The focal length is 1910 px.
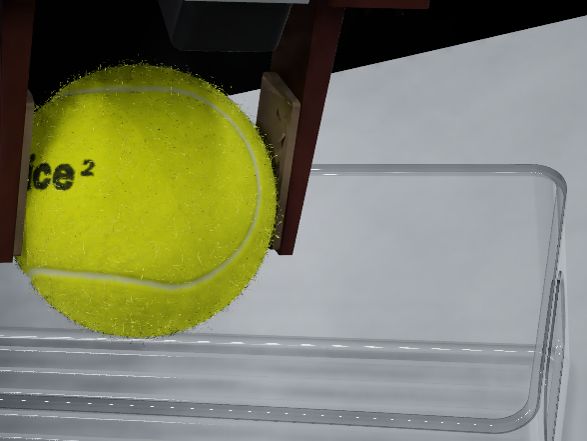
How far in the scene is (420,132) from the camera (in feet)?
2.221

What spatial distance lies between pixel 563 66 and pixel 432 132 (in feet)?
0.188

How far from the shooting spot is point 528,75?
69.2 cm

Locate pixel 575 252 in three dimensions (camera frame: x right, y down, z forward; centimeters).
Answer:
(9.1, 1.0, 61.6)

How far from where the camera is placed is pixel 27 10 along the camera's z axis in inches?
16.53

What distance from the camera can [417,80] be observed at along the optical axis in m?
0.700

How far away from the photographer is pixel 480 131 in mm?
672

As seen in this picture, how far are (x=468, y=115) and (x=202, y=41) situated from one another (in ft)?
0.963

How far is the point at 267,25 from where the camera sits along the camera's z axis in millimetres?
399

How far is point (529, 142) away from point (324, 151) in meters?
0.072

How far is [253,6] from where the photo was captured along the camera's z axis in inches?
15.51

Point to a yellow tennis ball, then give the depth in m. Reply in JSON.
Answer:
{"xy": [143, 164], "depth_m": 0.430}

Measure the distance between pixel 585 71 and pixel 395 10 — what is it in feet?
0.845

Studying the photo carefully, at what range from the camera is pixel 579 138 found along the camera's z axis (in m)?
0.660

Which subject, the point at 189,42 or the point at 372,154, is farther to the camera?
the point at 372,154

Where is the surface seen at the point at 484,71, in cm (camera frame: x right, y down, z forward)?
(7.0, -5.4, 69.8)

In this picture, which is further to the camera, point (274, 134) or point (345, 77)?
point (345, 77)

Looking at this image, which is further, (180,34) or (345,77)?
(345,77)
